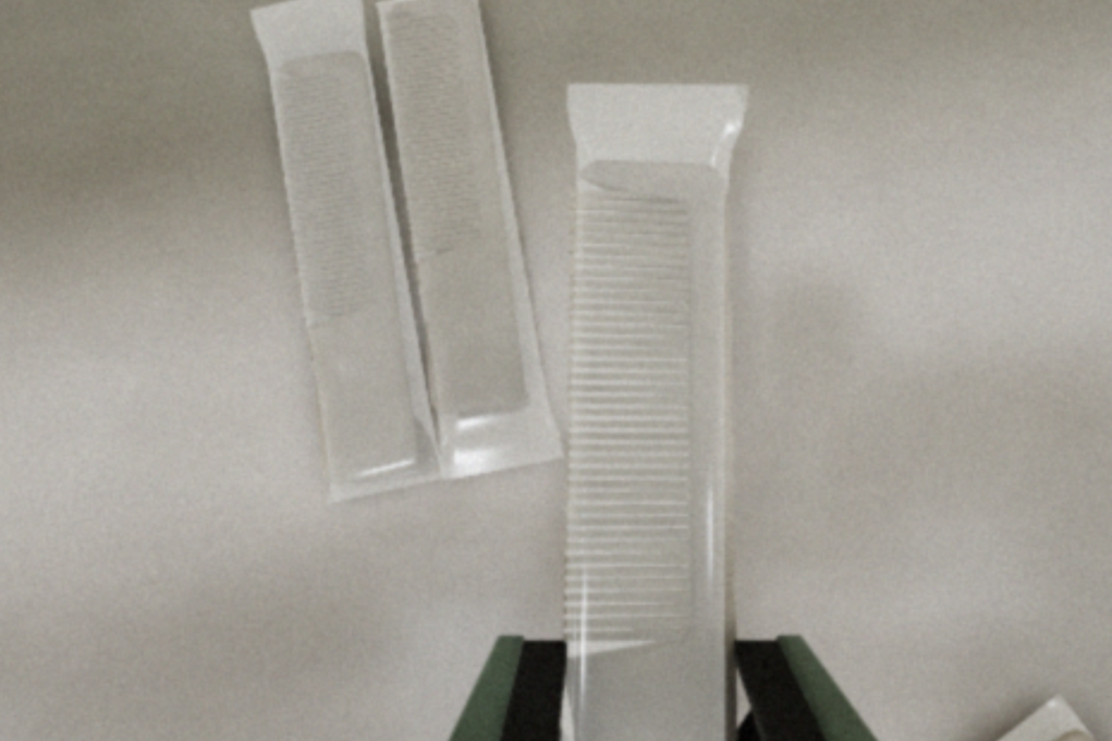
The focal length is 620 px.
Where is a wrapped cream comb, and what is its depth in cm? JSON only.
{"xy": [680, 562], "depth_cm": 10.6}
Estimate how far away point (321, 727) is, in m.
0.175
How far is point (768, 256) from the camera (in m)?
0.195
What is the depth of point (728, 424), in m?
0.111
